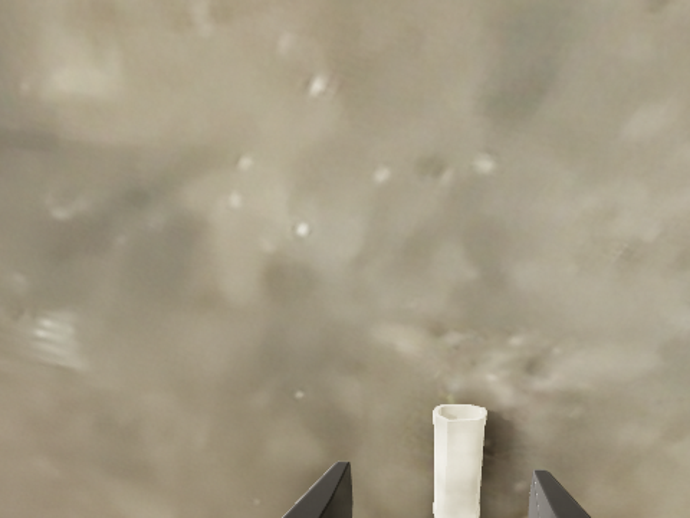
At what distance from the camera does the spot at [475, 433] appear? Measure in centimeters. -> 11.3
How far is the white rectangular tube from the end effector fingertips? Measure in centimeters. -> 1.9
what's the forward distance to the spot at [465, 443] from the fingertips along the tool axis
Measure in centimeters. -> 1.2
